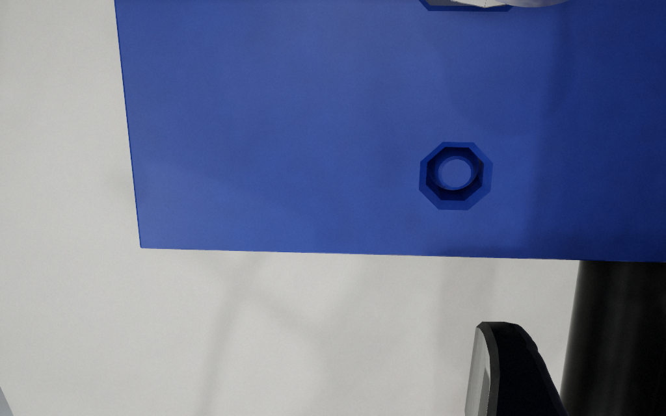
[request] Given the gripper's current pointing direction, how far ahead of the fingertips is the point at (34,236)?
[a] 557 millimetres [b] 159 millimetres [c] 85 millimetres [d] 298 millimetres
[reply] c
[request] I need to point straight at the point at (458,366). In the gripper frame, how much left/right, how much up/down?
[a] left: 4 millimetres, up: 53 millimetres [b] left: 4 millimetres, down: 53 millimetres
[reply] b
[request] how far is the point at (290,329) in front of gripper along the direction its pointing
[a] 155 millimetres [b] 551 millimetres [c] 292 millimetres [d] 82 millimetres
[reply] d
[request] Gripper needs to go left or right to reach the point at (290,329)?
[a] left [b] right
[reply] a
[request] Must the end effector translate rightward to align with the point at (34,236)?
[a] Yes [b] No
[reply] b
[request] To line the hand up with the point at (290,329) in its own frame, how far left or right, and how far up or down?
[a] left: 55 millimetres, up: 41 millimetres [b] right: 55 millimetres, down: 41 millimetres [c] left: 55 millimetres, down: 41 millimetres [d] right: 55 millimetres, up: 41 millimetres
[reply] c
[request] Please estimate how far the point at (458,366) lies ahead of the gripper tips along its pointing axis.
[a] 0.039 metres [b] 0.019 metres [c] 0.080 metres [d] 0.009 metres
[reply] c
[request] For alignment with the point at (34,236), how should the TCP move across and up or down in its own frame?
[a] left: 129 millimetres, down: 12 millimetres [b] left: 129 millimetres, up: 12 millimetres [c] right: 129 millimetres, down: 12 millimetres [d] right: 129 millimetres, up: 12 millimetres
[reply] a
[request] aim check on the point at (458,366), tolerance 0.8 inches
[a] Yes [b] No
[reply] b
